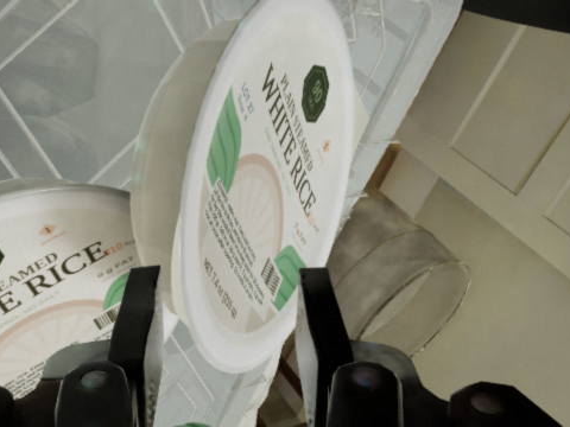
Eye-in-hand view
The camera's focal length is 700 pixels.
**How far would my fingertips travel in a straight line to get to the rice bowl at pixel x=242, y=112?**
approx 7.8 cm

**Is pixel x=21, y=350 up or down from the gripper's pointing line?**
For pointing at pixel x=21, y=350, the required vertical shift in gripper coordinates is down.

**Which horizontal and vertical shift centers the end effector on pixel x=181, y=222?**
Shift 1.3 cm to the left and 0.5 cm up.

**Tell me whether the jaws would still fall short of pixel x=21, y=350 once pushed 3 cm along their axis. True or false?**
True.

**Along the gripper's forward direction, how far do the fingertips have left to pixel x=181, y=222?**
That'd be 3.2 cm.

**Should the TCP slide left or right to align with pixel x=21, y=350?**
My answer: left.

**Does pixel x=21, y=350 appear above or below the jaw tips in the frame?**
Pixel x=21, y=350 appears below the jaw tips in the frame.

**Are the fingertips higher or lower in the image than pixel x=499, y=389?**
In the image, the fingertips appear higher than pixel x=499, y=389.

